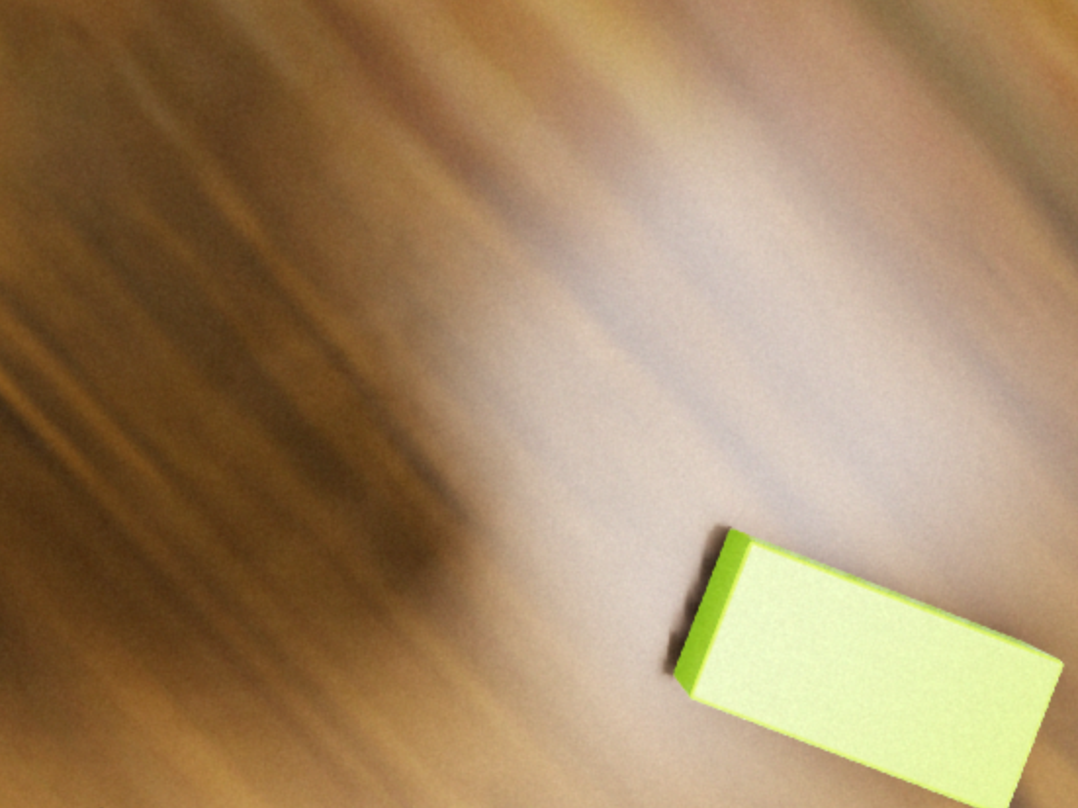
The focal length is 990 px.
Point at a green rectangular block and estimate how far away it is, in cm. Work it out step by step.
Location: (844, 675)
Edge pixels: (698, 608), (1034, 738)
Size in the image = sqrt((1034 - 698)**2 + (738 - 608)**2) = 360 px
Actual size ~ 5.7 cm
Depth = focal length * actual size / size in the image = 990 * 5.7 / 360 = 15.7 cm
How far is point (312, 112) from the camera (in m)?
0.164
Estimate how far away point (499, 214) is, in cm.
16.6
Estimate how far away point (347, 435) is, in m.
0.165
